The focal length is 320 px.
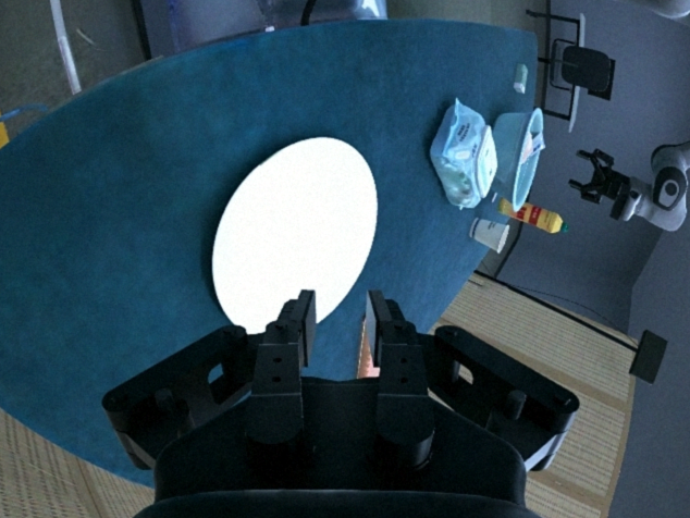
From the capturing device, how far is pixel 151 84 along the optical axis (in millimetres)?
155

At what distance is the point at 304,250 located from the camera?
0.322 meters

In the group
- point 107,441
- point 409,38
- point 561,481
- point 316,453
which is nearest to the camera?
point 316,453

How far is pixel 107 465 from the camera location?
0.211 meters

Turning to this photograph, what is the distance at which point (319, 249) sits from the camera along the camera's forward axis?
0.339 meters

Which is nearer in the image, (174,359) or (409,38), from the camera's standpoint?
(174,359)

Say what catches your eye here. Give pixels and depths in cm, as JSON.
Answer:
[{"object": "white plate", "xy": [275, 241], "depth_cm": 28.7}, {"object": "paper cup", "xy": [497, 236], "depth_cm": 70.0}, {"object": "yellow bottle", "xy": [546, 219], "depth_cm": 81.0}]

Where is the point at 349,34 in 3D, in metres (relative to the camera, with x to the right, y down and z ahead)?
(0.005, -0.215, 0.252)

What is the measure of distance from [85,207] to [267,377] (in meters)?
0.175

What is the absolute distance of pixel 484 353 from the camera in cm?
9.3

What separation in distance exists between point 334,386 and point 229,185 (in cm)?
19.7

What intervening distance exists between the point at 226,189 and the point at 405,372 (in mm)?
206

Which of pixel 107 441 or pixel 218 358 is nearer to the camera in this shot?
pixel 218 358

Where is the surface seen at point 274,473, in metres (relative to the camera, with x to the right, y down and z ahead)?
(-0.014, 0.043, 0.052)

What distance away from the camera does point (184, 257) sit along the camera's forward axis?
0.739 feet

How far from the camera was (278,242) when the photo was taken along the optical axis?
290 millimetres

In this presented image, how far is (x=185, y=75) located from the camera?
16.9cm

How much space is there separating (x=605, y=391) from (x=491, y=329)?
68.9cm
